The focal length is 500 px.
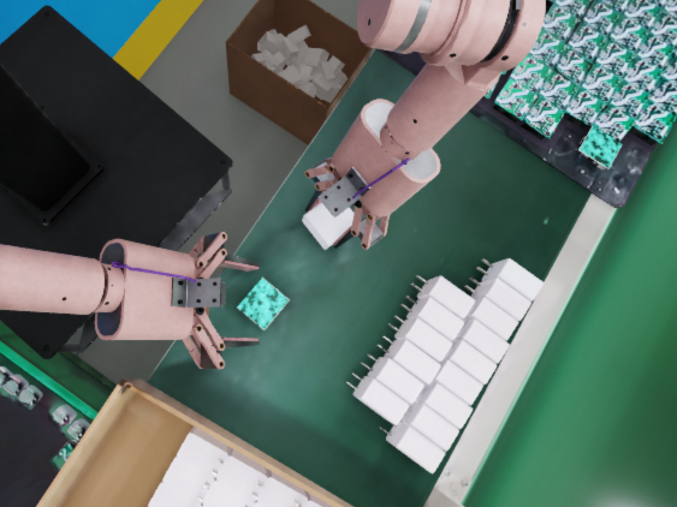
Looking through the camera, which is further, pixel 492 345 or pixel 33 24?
pixel 33 24

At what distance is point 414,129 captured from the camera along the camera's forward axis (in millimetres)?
410

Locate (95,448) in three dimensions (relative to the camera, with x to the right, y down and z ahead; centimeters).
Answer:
(-26.9, 21.6, 53.7)

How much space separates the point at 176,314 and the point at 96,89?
83.9 centimetres

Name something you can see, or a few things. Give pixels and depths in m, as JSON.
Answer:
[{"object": "green circuit board", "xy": [262, 308], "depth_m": 0.599}, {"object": "green pcb", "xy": [672, 36], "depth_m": 0.768}, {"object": "white rectangular block", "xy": [492, 352], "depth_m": 0.609}]

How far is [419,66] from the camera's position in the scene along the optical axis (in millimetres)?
713

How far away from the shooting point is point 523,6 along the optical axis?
1.016 feet

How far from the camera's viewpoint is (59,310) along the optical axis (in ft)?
1.25

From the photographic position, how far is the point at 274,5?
1355mm

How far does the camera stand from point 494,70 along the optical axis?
1.134ft

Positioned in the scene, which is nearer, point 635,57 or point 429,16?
point 429,16

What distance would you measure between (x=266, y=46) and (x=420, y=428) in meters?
1.09

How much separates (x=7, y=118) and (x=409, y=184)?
2.097 ft

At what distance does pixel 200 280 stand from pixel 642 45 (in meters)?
0.70

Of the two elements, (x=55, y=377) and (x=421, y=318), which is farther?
(x=55, y=377)

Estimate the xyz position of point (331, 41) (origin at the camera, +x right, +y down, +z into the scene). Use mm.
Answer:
(-22, -571, 1361)

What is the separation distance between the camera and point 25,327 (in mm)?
966

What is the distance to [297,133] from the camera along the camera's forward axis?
1.45 metres
